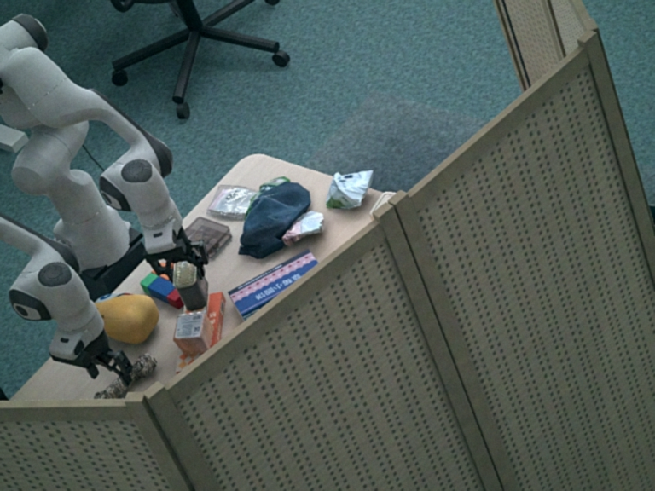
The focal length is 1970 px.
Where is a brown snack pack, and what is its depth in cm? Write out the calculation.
Pixel: (199, 329)
Endpoints: (190, 313), (195, 353)
Apparent size = √((195 - 190)² + (353 - 313)²) = 40 px
Real size ≈ 9.6 cm
Distance from the camera = focal length · real size / apparent size = 1970 · 9.6 / 40 = 472.8 cm
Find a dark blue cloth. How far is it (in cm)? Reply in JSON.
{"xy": [263, 221], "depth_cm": 464.0}
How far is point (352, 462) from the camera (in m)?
3.27
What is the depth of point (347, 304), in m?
3.11
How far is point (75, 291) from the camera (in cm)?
407.4
